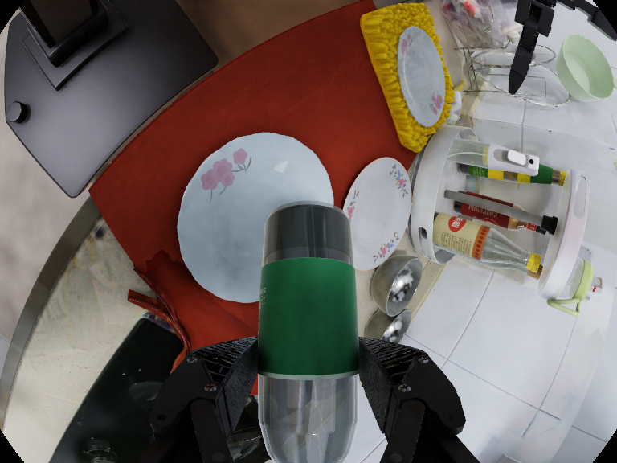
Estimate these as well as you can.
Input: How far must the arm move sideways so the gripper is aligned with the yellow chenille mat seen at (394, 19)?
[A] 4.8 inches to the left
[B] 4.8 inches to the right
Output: [B]
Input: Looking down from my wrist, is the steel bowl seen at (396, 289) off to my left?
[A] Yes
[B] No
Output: [B]
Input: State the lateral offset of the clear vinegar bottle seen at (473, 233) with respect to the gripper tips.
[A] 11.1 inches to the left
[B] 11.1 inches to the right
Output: [B]
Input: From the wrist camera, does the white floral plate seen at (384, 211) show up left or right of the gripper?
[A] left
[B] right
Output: [B]
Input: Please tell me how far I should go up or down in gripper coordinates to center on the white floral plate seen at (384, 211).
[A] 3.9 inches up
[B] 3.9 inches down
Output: [A]
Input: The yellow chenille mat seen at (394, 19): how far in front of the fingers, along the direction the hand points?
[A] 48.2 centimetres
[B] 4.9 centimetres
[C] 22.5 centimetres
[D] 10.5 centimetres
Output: [D]
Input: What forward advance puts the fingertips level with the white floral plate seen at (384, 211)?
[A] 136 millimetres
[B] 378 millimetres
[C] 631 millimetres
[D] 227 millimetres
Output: [D]
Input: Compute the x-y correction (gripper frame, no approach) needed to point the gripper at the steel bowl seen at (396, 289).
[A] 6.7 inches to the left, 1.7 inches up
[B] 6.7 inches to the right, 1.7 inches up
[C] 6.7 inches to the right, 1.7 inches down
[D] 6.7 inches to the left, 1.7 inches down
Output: [C]
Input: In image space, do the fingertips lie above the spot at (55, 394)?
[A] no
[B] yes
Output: [B]
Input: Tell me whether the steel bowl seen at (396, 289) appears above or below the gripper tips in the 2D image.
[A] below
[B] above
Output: [B]
